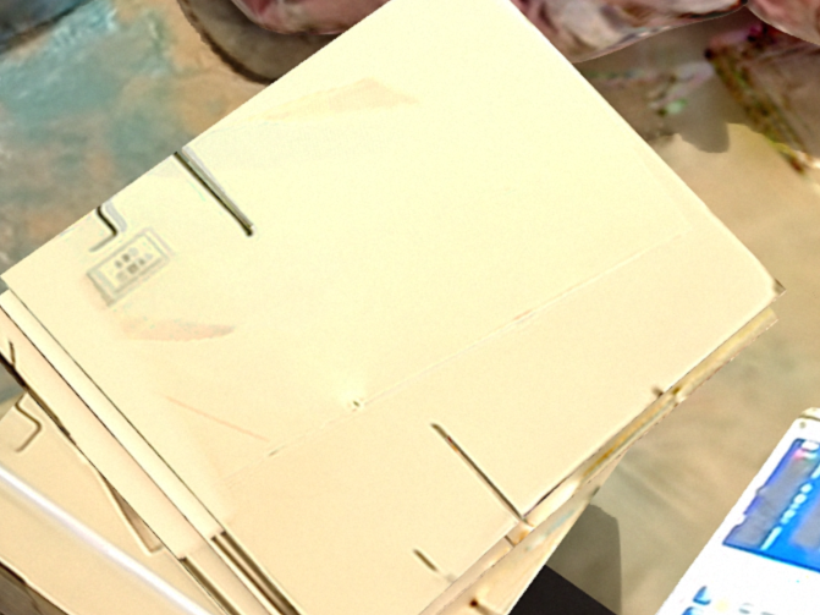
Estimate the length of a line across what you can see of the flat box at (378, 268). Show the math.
Physical size ≈ 32.6 cm
Edges: (237, 108), (566, 480)
Apparent size = √((566 − 237)² + (480 − 108)²) = 497 px
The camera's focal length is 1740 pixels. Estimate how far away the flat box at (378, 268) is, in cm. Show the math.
Distance = focal length × physical size ÷ apparent size = 1740 × 32.6 ÷ 497 = 114.1 cm
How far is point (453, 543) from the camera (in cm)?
106.9
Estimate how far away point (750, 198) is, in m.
1.49
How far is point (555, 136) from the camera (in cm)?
117.5
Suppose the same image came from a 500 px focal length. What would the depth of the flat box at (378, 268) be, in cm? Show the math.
Distance = focal length × physical size ÷ apparent size = 500 × 32.6 ÷ 497 = 32.8 cm
